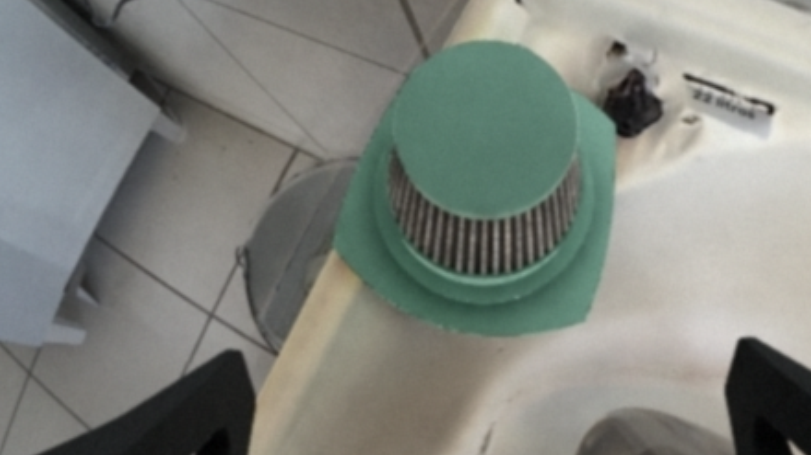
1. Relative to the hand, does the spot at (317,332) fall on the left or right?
The answer is left.
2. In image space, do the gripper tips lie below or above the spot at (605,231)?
The gripper tips appear below the spot at (605,231) in the 2D image.
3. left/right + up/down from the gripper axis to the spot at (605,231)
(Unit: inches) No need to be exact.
It's 2in right and 2in down in the gripper's frame.
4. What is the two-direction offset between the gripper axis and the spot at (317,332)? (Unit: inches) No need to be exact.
The alignment correction needed for the spot at (317,332) in the end effector's frame is 3in left and 3in down.
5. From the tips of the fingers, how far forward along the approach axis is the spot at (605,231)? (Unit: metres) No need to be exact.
Something like 0.13m.
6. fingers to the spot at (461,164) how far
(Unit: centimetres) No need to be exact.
I estimate 6cm.
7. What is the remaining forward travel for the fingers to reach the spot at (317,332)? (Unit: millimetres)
About 109mm.
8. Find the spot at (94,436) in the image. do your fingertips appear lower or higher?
In the image, the fingertips appear higher than the spot at (94,436).
